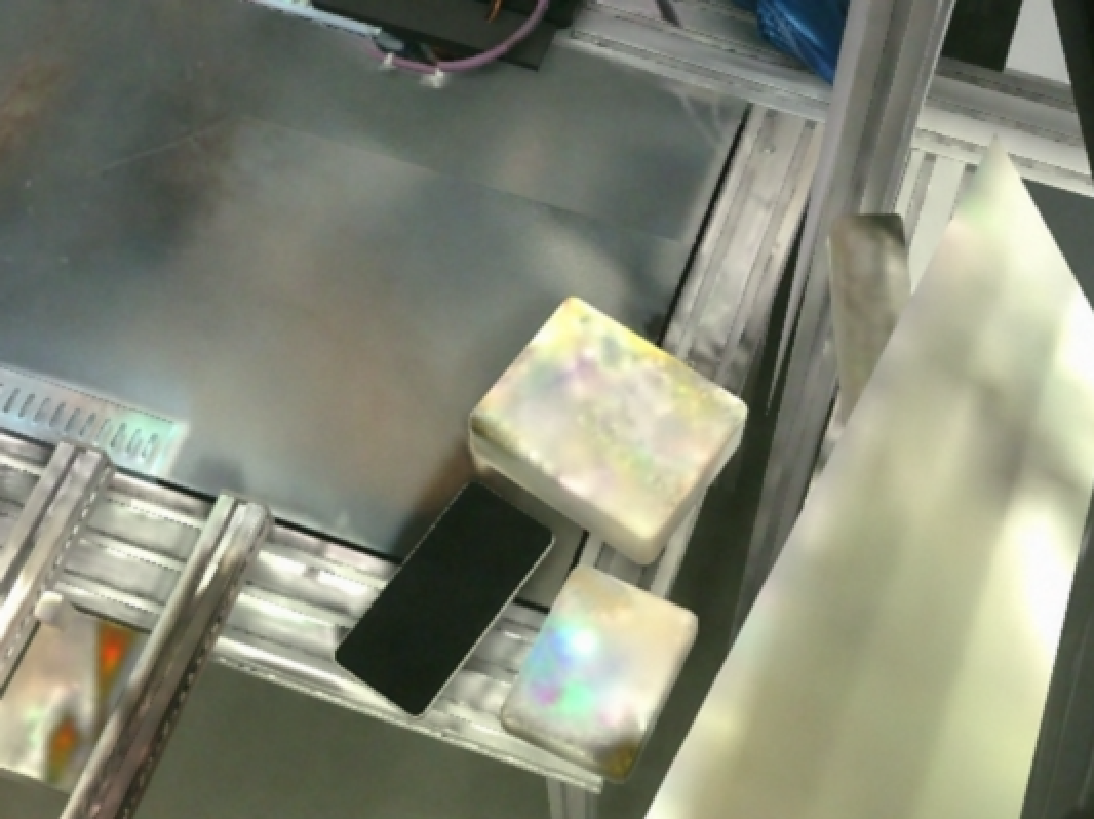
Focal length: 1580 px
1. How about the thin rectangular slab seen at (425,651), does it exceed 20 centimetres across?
no
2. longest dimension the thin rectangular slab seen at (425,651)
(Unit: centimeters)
14.5 centimetres
